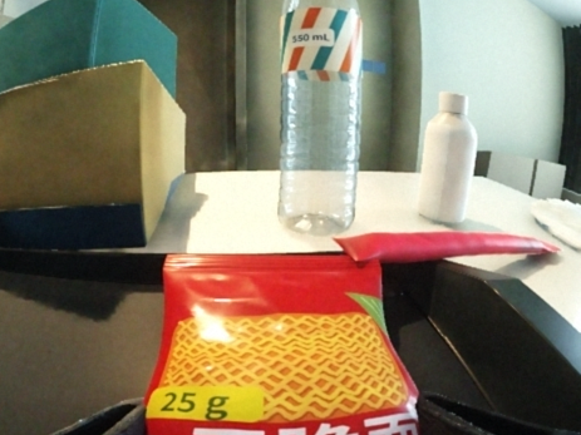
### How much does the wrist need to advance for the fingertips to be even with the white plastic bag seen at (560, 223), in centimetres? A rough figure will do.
roughly 13 centimetres

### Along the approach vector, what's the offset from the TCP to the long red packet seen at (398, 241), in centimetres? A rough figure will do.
roughly 5 centimetres

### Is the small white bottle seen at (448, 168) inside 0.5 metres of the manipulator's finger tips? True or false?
true

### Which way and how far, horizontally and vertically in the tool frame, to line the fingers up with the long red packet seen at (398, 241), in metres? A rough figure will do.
0.06 metres right and 0.05 metres up

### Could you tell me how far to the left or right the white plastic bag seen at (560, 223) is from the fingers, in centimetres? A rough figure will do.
35 centimetres right

